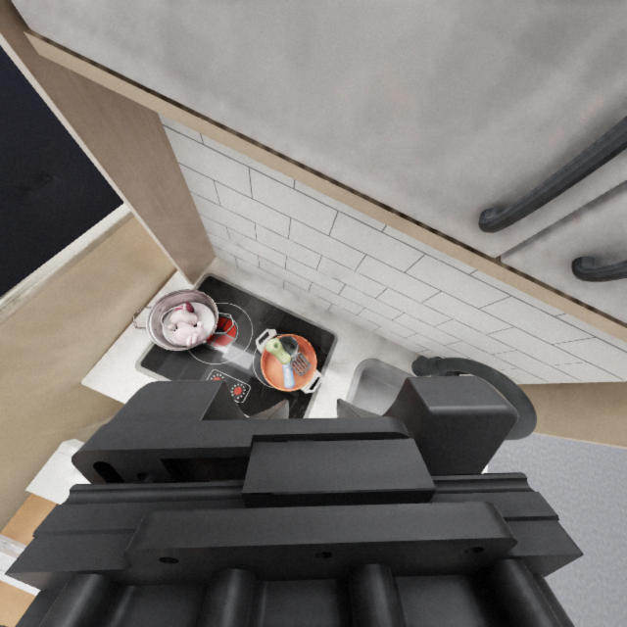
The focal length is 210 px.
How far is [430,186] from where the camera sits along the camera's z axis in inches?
3.86

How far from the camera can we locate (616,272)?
8.4 centimetres

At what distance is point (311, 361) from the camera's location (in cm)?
34.5

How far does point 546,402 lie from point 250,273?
1.675 ft

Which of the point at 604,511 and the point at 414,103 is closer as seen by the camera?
the point at 414,103

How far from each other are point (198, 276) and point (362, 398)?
38.5 centimetres

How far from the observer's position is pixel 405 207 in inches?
4.37

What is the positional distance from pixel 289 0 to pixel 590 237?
0.486 feet

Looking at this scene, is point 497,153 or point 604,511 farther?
point 604,511

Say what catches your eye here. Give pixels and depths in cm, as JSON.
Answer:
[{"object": "green toy", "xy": [278, 349], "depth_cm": 29.8}, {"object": "orange pot", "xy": [267, 370], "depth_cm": 33.4}, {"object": "silver container", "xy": [154, 324], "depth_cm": 31.1}]

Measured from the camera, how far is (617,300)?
0.108 metres

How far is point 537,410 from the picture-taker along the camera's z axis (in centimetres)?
30.7

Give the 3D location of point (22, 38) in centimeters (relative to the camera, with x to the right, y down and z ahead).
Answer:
(-16.0, -15.1, 11.4)

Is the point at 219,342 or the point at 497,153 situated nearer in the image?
the point at 497,153

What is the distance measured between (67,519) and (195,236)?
0.346 meters

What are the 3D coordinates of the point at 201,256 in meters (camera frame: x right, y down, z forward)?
(-0.188, -0.096, 0.348)

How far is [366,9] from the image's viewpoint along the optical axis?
0.210 ft

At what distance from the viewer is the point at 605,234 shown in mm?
87
